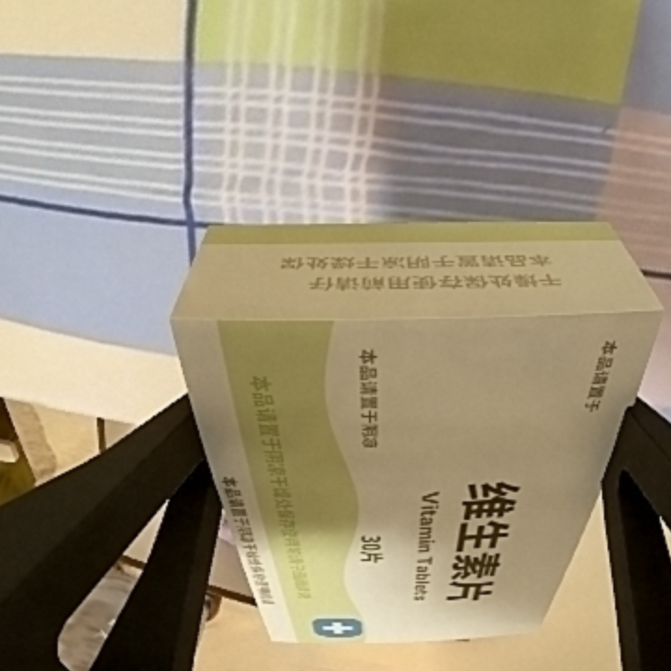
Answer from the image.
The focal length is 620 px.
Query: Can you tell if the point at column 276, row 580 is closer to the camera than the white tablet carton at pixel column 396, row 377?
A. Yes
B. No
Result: B
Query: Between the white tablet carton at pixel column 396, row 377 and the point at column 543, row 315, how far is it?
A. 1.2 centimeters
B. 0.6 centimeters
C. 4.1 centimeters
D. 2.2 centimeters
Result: D
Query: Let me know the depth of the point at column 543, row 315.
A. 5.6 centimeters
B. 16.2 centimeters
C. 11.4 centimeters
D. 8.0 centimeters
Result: D
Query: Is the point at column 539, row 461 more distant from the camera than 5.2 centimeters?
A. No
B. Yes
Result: B
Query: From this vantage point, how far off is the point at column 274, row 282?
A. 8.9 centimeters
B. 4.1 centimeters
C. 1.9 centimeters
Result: A
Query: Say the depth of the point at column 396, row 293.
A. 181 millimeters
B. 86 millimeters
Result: B
